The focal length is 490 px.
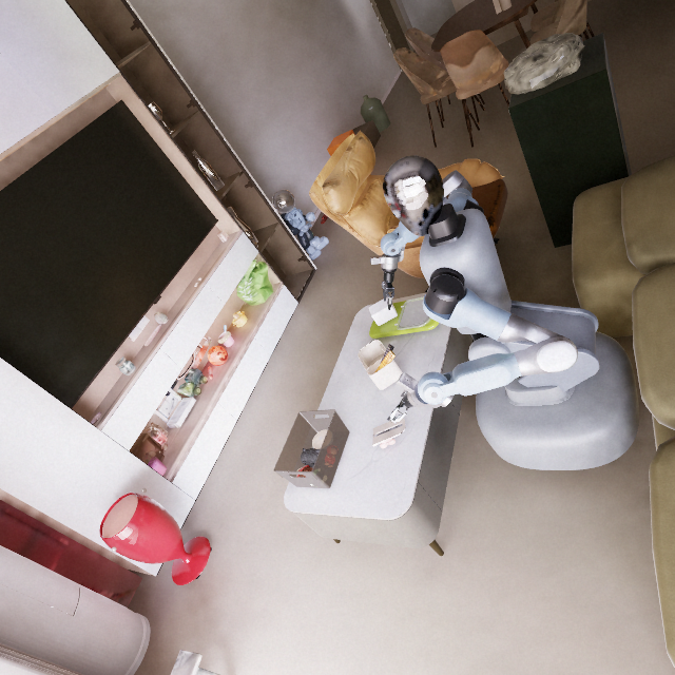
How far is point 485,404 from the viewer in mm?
1913

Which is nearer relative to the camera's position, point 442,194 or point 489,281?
point 442,194

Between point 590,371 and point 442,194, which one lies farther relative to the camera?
point 590,371

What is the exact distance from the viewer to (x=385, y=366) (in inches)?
80.68

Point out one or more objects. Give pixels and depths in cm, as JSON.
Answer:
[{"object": "slotted plate", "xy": [386, 441], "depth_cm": 185.8}, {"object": "smoky grey storage box", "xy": [331, 456], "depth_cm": 190.3}, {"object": "beige divided storage box", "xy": [370, 350], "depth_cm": 225.1}]

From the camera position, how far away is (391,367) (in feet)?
6.76

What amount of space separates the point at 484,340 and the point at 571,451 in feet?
1.61

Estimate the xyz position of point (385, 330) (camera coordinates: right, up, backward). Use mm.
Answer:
(230, 33, -2341)

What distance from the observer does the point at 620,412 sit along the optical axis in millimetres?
1634

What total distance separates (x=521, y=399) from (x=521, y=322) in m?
0.55

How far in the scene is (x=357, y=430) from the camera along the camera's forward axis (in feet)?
6.63

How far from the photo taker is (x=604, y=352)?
1794 mm

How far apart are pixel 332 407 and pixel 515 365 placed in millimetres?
1019

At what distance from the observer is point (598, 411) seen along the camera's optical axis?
5.418 feet

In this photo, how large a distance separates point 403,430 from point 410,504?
0.29 m

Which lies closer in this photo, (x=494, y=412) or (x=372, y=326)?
(x=494, y=412)

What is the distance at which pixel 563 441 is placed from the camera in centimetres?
166.9

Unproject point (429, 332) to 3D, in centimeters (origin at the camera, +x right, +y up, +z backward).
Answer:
(41.9, 2.2, -221.1)
